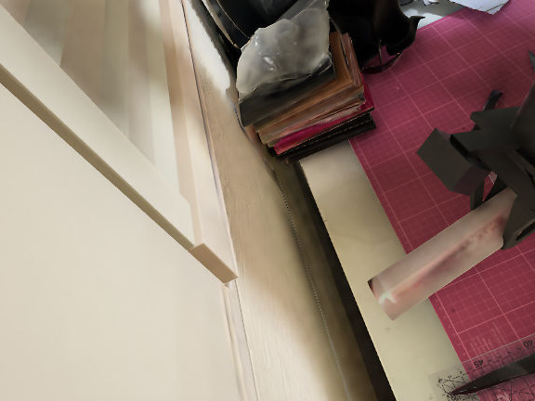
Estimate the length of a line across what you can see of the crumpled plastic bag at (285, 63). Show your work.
Actual span: about 8.1 cm
Edges: (272, 24), (293, 85)
Span in pixels = sqrt((293 - 272)^2 + (85 - 24)^2) = 65 px
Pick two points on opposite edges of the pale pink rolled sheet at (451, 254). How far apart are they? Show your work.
Actual span: about 4.1 cm
Edges: (437, 233), (463, 272)
Span in pixels = sqrt((463 - 437)^2 + (272 - 233)^2) = 47 px
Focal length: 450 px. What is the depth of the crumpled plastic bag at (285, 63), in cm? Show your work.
Distance from the camera = focal length * actual span / span in pixels = 450 * 8.1 / 65 = 56.1 cm
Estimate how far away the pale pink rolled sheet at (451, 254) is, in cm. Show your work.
Distance from the camera = focal length * actual span / span in pixels = 450 * 4.1 / 47 = 39.3 cm
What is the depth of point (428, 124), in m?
0.619
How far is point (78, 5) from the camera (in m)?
0.243
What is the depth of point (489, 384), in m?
0.407
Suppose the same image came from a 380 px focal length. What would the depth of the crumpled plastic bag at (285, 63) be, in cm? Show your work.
Distance from the camera = focal length * actual span / span in pixels = 380 * 8.1 / 65 = 47.4 cm
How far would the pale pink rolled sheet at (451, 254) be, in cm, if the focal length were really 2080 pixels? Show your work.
Distance from the camera = focal length * actual span / span in pixels = 2080 * 4.1 / 47 = 181.4 cm
